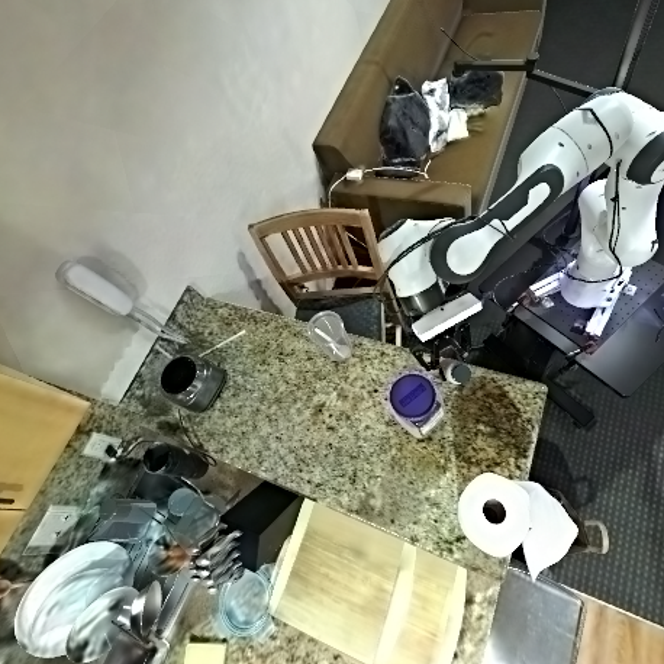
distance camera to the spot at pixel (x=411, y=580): 41.2 inches
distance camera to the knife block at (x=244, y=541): 41.3 inches
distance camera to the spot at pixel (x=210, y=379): 51.9 inches
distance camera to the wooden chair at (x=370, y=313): 67.4 inches
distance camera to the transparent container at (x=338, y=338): 44.0 inches
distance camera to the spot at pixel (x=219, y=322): 58.8 inches
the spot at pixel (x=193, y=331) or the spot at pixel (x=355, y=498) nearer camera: The spot at pixel (x=355, y=498)
